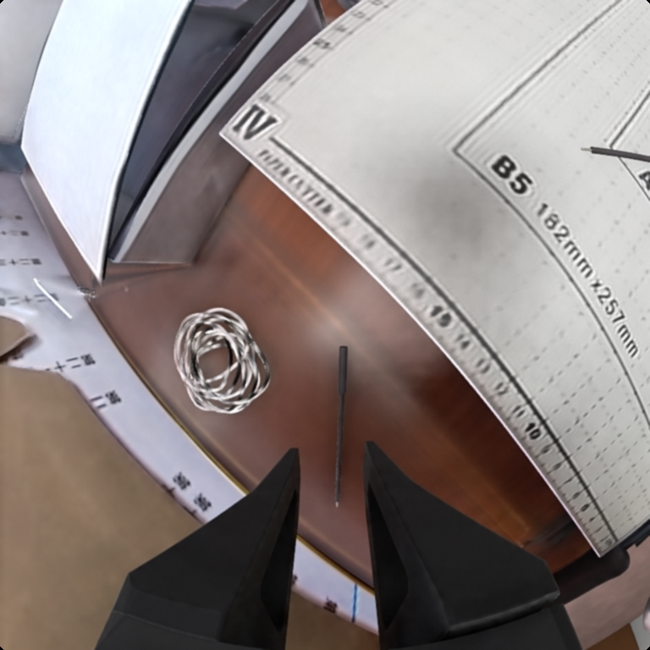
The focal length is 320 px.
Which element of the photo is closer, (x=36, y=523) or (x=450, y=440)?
(x=36, y=523)

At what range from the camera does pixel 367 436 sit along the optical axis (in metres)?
0.14

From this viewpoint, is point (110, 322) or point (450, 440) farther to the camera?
point (110, 322)

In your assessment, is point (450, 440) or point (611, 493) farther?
point (450, 440)

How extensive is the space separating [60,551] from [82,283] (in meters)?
0.20

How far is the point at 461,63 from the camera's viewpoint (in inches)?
2.80

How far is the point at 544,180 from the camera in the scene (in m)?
0.07

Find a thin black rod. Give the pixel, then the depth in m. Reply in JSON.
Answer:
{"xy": [598, 150], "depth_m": 0.061}

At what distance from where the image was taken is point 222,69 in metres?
0.09

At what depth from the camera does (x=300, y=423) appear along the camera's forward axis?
0.507 feet

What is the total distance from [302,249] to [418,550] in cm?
12.6

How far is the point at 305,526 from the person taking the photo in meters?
0.17

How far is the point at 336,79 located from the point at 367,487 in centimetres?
13.6

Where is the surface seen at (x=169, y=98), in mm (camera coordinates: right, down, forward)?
(-100, -146, 148)

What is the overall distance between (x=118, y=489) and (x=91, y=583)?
4.9 centimetres

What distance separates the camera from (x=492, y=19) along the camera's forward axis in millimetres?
63

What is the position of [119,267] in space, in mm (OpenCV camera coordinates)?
(-138, -39, 178)

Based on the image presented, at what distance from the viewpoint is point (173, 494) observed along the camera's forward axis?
136 mm
